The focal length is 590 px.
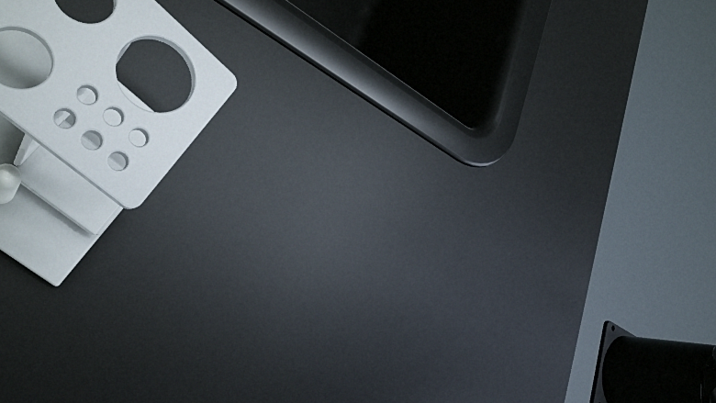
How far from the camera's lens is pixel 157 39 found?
0.231 meters

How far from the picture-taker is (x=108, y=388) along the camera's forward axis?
11.41 inches

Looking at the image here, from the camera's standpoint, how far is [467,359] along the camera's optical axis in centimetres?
42.1

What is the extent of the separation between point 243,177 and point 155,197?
0.170 ft

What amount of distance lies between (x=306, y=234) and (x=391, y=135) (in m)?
0.095

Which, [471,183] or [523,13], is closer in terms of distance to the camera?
[471,183]

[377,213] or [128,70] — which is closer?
[128,70]

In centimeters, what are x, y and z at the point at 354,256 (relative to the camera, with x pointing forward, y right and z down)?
(37.7, -0.2, 3.5)

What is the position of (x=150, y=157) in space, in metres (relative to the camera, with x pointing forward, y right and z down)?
(0.222, -0.079, -0.017)

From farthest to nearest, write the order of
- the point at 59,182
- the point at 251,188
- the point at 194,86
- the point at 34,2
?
1. the point at 251,188
2. the point at 59,182
3. the point at 194,86
4. the point at 34,2

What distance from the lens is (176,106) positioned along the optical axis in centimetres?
32.3

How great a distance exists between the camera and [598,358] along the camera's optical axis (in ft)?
1.750

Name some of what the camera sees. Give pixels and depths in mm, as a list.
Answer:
- white test tube rack [61,164]: 276 mm

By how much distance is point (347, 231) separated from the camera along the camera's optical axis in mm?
376

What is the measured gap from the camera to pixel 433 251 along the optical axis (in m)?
0.414

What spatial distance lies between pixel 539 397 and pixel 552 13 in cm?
31.6

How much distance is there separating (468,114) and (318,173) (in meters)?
0.165

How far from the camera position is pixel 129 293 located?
0.300 m
